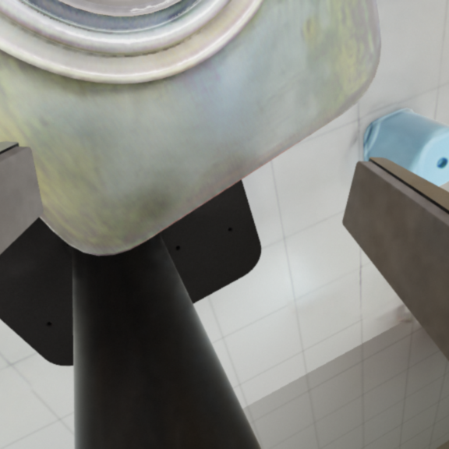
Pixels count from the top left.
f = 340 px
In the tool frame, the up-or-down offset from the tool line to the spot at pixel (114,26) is 0.04 m up.
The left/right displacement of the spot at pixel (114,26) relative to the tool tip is 0.03 m to the left.
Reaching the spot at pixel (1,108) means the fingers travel 0.07 m to the left, 0.01 m up and 0.05 m forward.
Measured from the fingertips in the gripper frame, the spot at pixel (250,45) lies 0.02 m to the right, 0.03 m up and 0.08 m forward.
